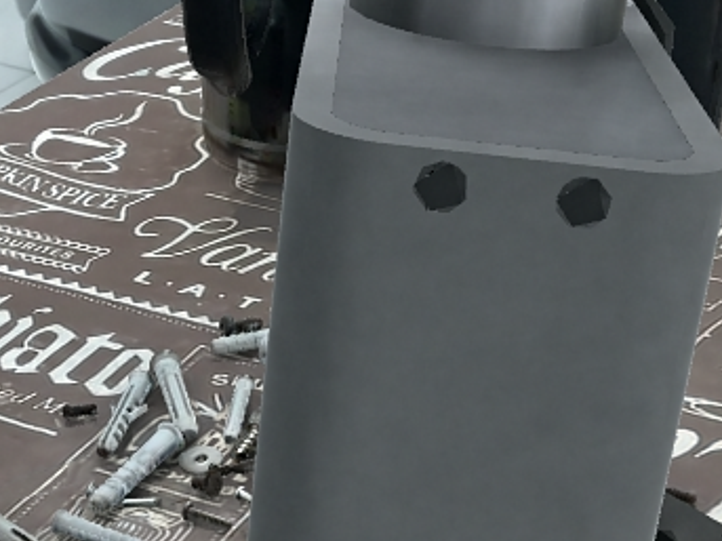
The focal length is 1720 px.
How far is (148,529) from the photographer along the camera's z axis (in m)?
0.494

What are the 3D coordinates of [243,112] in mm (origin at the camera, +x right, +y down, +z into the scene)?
(-47, -63, 683)

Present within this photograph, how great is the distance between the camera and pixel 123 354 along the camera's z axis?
22.72 inches

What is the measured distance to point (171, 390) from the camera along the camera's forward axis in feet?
1.778

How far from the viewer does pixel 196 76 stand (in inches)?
30.68

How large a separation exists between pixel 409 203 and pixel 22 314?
44.4 centimetres

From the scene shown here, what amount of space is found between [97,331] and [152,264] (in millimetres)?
49

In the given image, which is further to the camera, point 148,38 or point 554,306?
point 148,38

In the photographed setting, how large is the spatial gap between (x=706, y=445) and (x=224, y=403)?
150 millimetres

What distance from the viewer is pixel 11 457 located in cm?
52.7

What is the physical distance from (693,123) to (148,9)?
1867mm

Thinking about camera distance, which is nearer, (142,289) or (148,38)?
(142,289)

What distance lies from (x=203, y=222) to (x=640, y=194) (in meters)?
0.490

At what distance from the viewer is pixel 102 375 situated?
56.6 centimetres

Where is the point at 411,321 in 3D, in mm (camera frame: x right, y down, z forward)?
(5, 5, 181)

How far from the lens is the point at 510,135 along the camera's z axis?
18.2cm

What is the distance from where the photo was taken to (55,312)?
1.976 ft

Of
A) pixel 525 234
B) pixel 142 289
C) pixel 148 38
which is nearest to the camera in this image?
pixel 525 234

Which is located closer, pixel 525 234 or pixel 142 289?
pixel 525 234

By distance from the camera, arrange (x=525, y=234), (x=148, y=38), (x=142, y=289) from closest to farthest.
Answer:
(x=525, y=234), (x=142, y=289), (x=148, y=38)

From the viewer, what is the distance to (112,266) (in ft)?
2.067

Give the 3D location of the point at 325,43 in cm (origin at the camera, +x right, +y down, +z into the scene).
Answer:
(-0.4, -2.8, 21.4)
